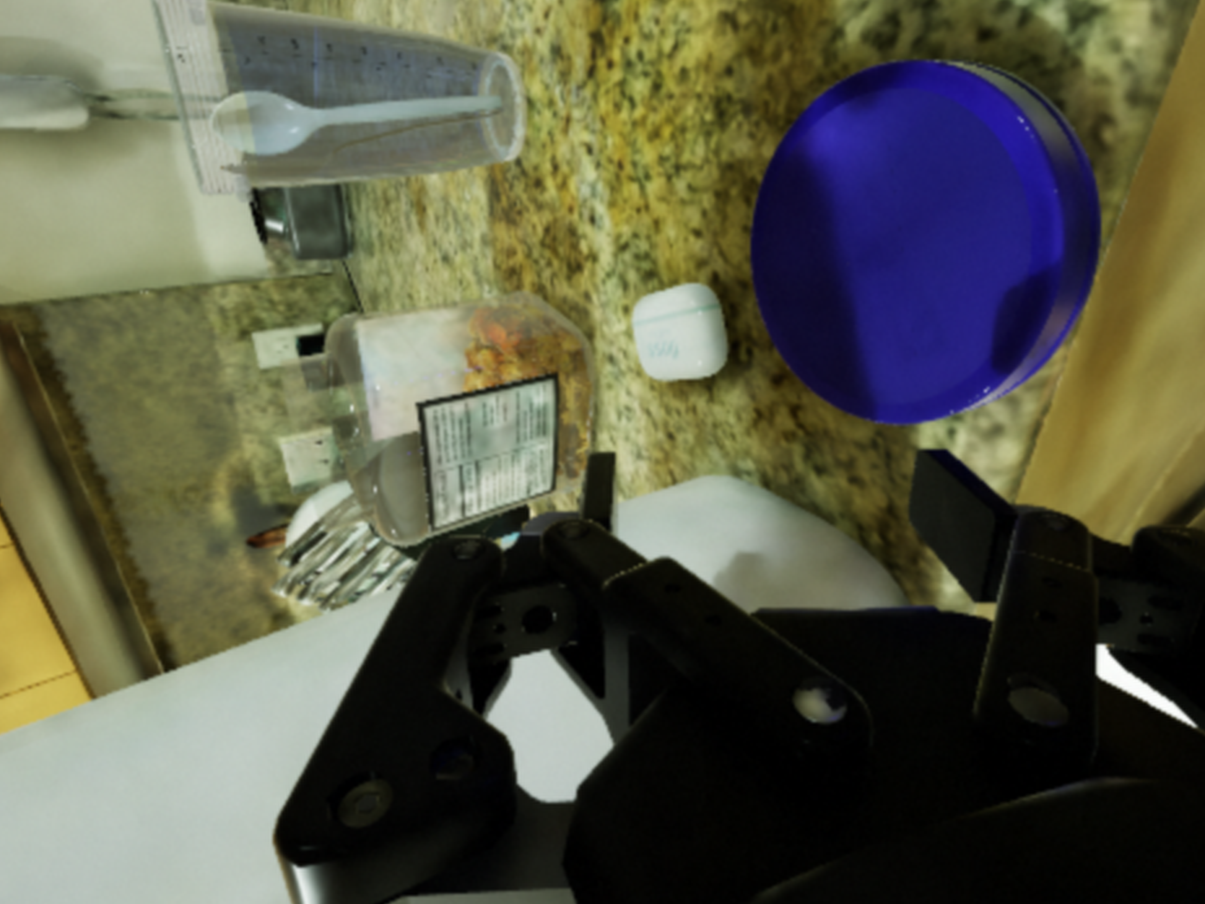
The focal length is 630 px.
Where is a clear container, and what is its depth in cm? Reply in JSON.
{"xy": [396, 89], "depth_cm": 35.1}
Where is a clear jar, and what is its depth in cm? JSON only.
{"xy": [494, 424], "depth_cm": 37.3}
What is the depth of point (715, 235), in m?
0.29
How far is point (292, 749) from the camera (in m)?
0.18
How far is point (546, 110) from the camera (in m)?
0.39
